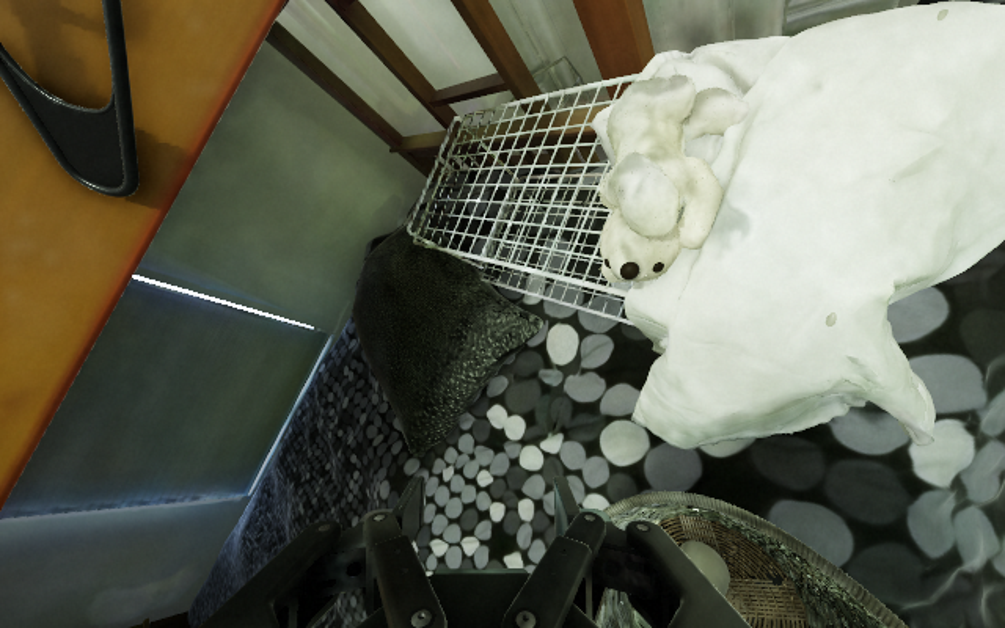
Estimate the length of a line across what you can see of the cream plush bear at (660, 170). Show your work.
True size ≈ 17.3 cm
Opposite edges: (626, 280), (690, 77)
Size in the image = √((690 − 626)² + (280 − 77)²) = 213 px
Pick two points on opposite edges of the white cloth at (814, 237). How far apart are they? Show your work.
True size ≈ 37.4 cm
Opposite edges: (814, 27), (814, 425)
Size in the image = 425 − 27 = 398 px
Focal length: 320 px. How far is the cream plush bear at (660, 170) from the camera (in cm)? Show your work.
Distance = focal length × true size ÷ size in the image = 320 × 17.3 ÷ 213 = 26.0 cm
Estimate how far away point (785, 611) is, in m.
0.399
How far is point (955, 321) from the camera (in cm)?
40.7
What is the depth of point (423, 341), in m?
0.786
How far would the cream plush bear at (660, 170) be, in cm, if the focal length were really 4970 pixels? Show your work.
Distance = focal length × true size ÷ size in the image = 4970 × 17.3 ÷ 213 = 403.7 cm
